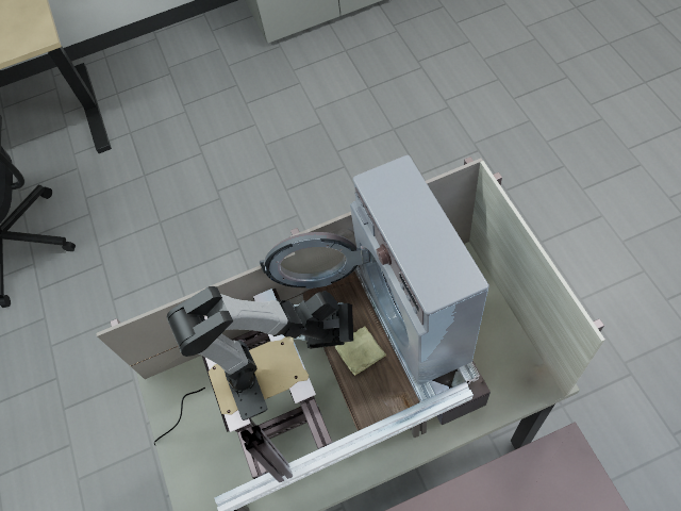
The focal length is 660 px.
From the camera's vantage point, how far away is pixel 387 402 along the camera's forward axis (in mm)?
1719

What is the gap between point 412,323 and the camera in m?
1.41

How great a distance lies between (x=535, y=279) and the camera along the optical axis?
167.2 cm

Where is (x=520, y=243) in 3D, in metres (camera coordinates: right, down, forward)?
(0.457, -0.031, 1.671)

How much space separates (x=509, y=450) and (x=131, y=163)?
223.7 cm

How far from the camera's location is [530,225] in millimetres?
2922

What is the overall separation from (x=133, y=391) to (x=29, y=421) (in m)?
0.44

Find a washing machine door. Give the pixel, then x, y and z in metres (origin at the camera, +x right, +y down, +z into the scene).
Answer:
[311,254], at (-0.074, -0.001, 1.661)

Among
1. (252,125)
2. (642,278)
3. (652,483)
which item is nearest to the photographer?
(652,483)

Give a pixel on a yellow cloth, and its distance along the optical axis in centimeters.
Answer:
[364,356], 178.2 centimeters

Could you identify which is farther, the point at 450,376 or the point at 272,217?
the point at 272,217

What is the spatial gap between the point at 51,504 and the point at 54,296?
2.992 feet

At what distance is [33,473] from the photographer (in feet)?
8.55

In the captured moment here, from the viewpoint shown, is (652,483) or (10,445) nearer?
(652,483)

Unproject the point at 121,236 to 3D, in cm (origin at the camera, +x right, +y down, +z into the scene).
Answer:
(-103.2, -8.8, 311.3)

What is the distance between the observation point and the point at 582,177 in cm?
301.6

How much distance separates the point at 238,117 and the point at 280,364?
200.8cm

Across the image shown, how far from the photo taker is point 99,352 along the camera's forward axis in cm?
283.1

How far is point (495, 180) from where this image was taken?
1.68 meters
